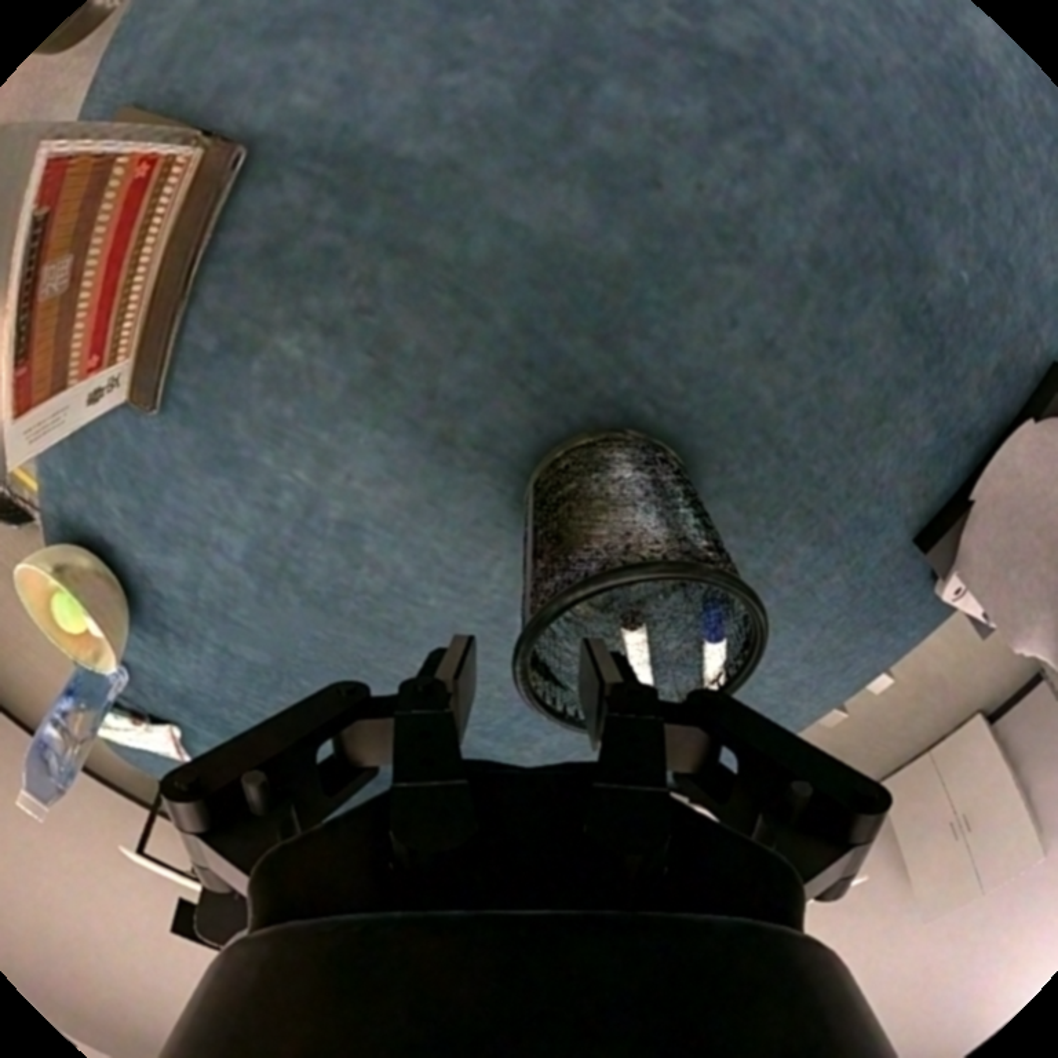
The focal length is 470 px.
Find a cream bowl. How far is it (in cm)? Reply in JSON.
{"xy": [92, 595], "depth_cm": 22.6}
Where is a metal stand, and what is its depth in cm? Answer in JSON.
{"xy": [159, 339], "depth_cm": 17.1}
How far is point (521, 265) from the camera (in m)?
0.165
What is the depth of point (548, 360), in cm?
18.9
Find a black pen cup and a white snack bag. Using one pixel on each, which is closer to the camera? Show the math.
Black pen cup: pixel (609, 528), depth ≈ 14.6 cm
White snack bag: pixel (131, 733), depth ≈ 38.3 cm
Depths: 14.6 < 38.3
Answer: black pen cup
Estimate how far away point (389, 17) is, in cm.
9.9
